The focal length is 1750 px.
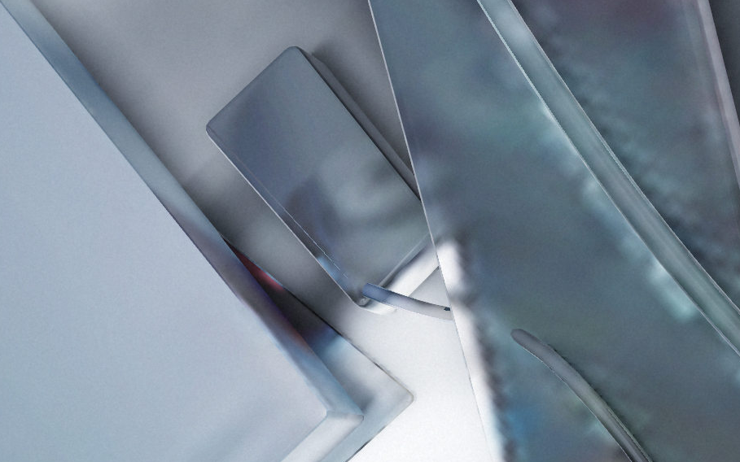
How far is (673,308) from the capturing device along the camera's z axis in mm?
352

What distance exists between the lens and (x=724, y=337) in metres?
0.342

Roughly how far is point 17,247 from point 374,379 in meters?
0.090

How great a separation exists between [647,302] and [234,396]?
97 mm

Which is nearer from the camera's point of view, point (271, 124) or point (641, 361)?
point (641, 361)

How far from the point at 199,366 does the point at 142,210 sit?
0.129ft

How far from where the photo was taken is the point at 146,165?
42.0 centimetres

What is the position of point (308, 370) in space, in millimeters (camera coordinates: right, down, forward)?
(-14, 32, 397)

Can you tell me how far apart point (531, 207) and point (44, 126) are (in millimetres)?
125

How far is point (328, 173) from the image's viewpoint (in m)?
0.402

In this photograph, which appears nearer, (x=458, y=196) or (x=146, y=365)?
(x=458, y=196)

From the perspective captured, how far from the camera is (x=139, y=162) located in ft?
1.366

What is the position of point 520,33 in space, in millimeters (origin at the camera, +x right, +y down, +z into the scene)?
(31, -41, 360)

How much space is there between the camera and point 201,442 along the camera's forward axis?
0.393 m

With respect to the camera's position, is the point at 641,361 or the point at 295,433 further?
the point at 295,433

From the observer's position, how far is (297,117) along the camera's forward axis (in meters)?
0.406

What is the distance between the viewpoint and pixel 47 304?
410 millimetres
